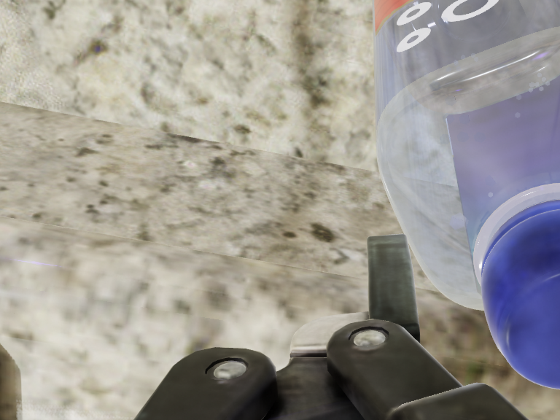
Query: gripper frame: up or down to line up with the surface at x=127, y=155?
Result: down
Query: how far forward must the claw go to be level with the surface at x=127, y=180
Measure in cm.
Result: 12.8 centimetres
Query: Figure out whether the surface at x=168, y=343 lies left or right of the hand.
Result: left
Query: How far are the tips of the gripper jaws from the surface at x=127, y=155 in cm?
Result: 18.8 centimetres
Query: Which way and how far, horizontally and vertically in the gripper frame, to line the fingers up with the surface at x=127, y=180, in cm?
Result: left by 11.5 centimetres, down by 2.9 centimetres
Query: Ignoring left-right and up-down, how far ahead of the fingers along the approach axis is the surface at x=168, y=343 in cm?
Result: 5.3 centimetres
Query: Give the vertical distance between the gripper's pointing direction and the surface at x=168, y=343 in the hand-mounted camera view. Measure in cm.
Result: down by 4.8 centimetres
